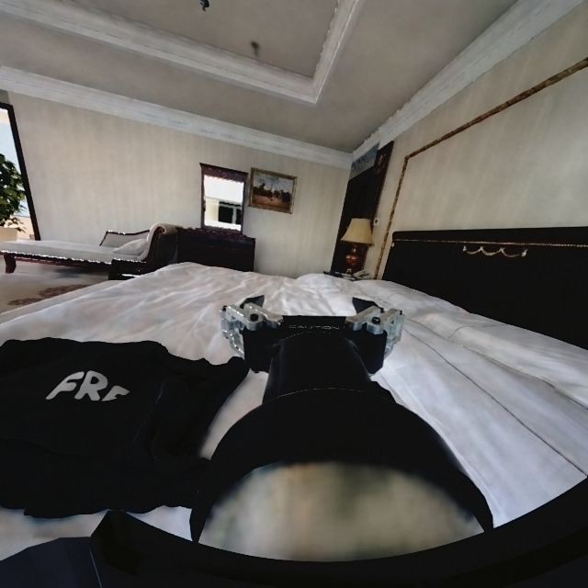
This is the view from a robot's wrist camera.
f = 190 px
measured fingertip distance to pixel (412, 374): 448mm
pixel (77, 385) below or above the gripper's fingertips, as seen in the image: below
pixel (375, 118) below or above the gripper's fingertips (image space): above
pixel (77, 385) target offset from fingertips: left 407mm, down 185mm, forward 41mm
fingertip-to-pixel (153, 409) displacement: left 241mm, down 194mm, forward 5mm
